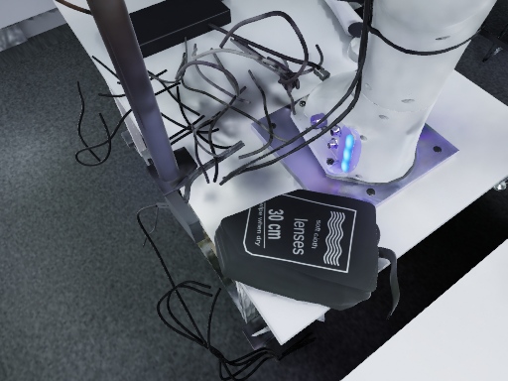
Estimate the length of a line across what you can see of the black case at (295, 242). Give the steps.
Physical size ≈ 24.9 cm
Opposite edges: (219, 225), (396, 265)
Apparent size = sqrt((396 - 219)^2 + (265 - 225)^2) = 181 px
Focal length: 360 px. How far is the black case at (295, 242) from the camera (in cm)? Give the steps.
Depth = focal length * physical size / apparent size = 360 * 24.9 / 181 = 49.5 cm
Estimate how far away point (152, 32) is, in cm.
76.4
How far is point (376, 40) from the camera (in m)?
0.407
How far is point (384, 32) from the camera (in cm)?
38.2
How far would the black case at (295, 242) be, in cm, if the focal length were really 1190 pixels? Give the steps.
Depth = focal length * physical size / apparent size = 1190 * 24.9 / 181 = 163.7 cm
